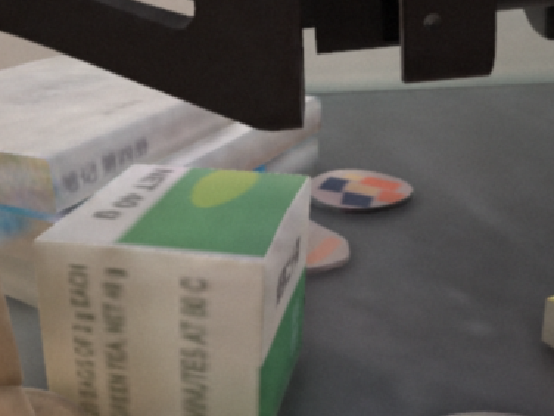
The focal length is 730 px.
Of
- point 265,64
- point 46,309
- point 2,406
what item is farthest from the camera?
point 46,309

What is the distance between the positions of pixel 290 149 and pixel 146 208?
22.4cm

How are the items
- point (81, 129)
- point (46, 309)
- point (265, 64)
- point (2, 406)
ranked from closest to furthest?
1. point (265, 64)
2. point (2, 406)
3. point (46, 309)
4. point (81, 129)

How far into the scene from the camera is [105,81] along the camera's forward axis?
1.402ft

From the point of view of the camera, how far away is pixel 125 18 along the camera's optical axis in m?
0.105

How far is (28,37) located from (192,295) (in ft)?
0.399

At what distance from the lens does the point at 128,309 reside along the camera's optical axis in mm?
228

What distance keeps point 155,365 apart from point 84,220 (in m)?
0.054

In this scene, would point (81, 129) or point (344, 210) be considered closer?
point (81, 129)

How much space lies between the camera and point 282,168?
458 millimetres

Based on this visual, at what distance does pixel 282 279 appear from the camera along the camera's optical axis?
0.803 ft

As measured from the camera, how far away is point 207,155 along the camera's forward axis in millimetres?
379

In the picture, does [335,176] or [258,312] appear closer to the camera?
[258,312]

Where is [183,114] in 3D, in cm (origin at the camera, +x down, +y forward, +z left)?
(-4.9, 38.0, 4.9)

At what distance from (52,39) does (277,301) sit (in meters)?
0.146

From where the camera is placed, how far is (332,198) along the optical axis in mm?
452

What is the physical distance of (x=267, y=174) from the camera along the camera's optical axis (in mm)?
284

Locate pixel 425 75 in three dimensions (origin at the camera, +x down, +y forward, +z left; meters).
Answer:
(-0.021, 0.117, -0.023)

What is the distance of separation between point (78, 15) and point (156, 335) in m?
0.141

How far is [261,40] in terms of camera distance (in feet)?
0.319

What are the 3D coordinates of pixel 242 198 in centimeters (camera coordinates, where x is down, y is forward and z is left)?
(-0.3, 26.1, 1.2)

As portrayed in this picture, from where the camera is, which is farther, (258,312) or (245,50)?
(258,312)

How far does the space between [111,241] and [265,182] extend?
7.2cm
